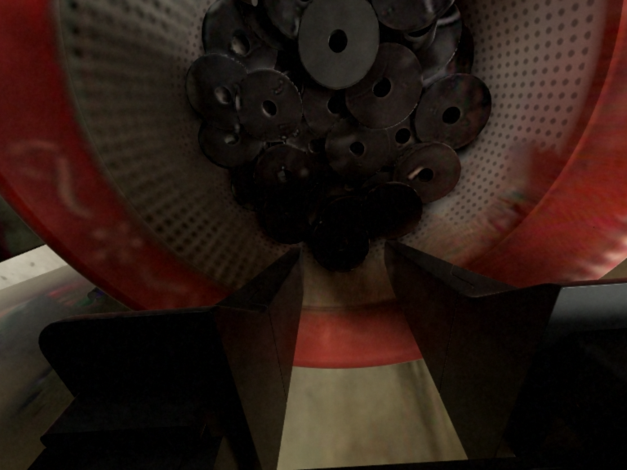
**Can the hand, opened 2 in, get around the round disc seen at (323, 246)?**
Yes

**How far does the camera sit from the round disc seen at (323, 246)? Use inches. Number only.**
5.2

